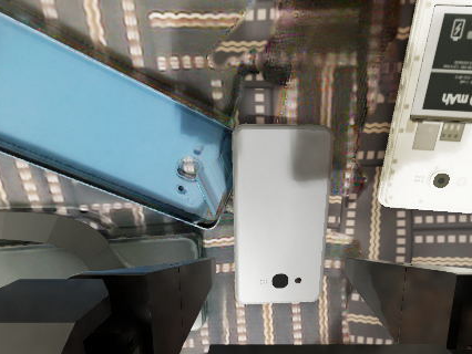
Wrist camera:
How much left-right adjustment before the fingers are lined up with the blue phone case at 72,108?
Left: 13.7 centimeters.
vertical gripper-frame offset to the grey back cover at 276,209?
Up: 3.2 centimeters.
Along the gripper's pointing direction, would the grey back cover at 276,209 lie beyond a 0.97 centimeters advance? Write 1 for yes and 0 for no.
1
